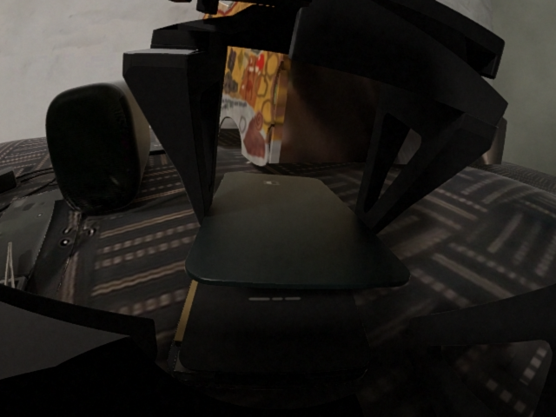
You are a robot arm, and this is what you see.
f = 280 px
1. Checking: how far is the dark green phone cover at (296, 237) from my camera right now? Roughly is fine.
The picture puts the dark green phone cover at (296, 237) at a depth of 10 centimeters.
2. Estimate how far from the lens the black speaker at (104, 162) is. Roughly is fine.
The depth of the black speaker at (104, 162) is 16 centimeters.
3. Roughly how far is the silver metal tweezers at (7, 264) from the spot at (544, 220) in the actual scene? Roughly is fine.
Taking depth into account, the silver metal tweezers at (7, 264) and the spot at (544, 220) are 36 centimeters apart.
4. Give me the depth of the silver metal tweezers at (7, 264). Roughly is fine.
From the lens, the silver metal tweezers at (7, 264) are about 10 centimeters away.
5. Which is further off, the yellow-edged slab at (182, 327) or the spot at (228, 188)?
When the yellow-edged slab at (182, 327) and the spot at (228, 188) are compared by camera distance, the farther is the spot at (228, 188).
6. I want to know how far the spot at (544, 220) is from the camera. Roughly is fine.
The distance from the camera to the spot at (544, 220) comes out to 15 centimeters.
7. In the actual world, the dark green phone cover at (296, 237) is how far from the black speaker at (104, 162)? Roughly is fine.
The actual distance between the dark green phone cover at (296, 237) and the black speaker at (104, 162) is close to 14 centimeters.
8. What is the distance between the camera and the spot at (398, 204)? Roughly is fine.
The spot at (398, 204) is at a depth of 10 centimeters.
